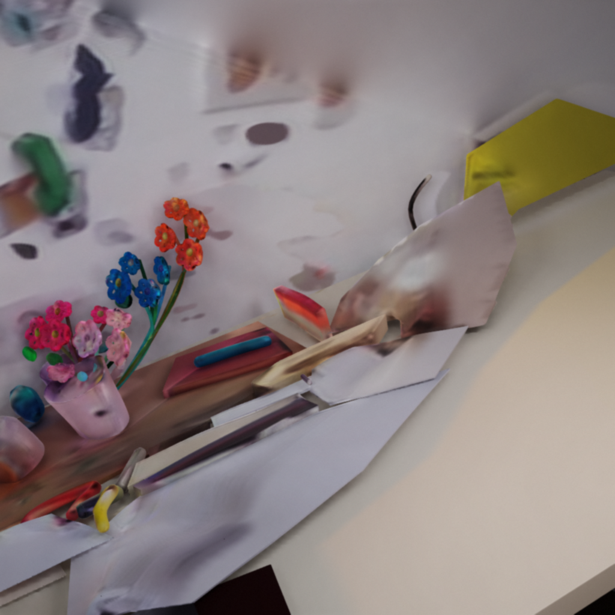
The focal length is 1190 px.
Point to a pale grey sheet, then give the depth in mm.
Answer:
(158, 529), 1124 mm

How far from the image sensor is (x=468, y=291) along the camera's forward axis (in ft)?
4.767

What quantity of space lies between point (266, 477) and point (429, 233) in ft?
1.657

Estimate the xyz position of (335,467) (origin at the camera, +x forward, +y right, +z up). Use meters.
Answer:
(1.169, 0.027, -0.157)

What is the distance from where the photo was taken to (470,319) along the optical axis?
4.688 feet

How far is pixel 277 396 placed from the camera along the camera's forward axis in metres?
1.351

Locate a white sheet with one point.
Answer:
(367,368)

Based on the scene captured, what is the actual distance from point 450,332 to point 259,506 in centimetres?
37.6

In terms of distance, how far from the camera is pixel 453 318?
4.697ft

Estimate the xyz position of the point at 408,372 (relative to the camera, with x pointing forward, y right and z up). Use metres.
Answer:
(1.335, 0.113, -0.073)

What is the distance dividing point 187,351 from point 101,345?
0.146 m

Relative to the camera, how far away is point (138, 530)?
1.133 metres

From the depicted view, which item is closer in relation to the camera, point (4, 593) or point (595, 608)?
point (4, 593)

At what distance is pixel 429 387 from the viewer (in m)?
1.308

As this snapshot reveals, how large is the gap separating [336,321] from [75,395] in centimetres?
34.0

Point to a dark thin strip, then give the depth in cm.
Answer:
(188,456), 124.4 cm

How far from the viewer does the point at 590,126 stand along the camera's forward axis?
1.805 m

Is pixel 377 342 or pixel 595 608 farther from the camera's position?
pixel 595 608

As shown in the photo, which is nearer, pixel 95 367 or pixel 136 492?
pixel 136 492

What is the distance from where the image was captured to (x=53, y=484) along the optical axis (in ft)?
4.127
